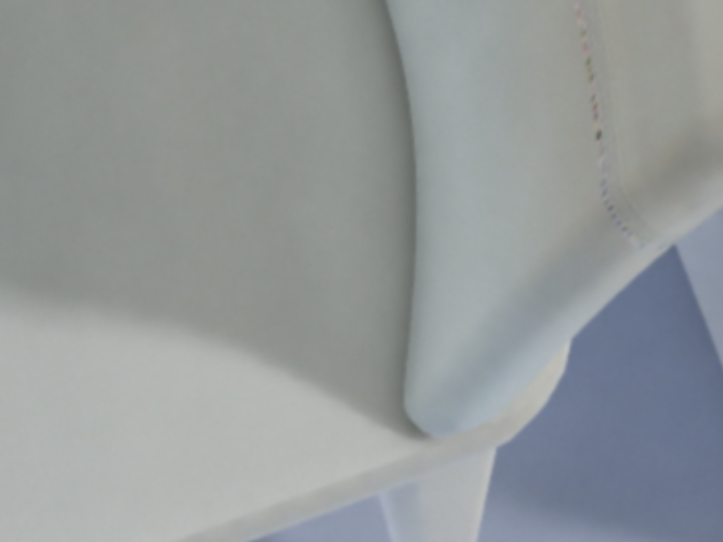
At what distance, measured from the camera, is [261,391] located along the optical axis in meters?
0.494

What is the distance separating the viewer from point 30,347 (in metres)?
0.489

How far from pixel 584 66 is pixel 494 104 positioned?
0.196 feet

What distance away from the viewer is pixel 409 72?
0.541 m

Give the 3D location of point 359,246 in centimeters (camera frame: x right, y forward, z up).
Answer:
(-0.1, 52.0, 0.8)

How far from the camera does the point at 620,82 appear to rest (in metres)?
0.395

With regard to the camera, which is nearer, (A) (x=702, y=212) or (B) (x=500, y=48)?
(A) (x=702, y=212)

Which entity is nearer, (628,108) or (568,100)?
(628,108)

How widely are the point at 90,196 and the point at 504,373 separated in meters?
0.154

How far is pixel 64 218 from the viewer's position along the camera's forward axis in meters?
0.508

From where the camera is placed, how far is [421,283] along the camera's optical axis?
51.0 centimetres

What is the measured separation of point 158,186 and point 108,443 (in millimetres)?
91

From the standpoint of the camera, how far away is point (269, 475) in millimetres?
484

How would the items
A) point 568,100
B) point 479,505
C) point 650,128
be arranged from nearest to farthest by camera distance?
1. point 650,128
2. point 568,100
3. point 479,505

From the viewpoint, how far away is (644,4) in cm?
39.1

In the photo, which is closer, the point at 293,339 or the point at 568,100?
the point at 568,100

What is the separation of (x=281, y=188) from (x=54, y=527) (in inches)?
5.37

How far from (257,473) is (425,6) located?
0.558 ft

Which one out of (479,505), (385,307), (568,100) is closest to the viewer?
(568,100)

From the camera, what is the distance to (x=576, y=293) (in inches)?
16.38

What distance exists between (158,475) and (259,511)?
34 millimetres

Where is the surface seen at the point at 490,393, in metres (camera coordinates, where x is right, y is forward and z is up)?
(0.039, 0.465, -0.037)

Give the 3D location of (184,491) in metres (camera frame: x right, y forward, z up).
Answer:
(-0.055, 0.478, -0.068)
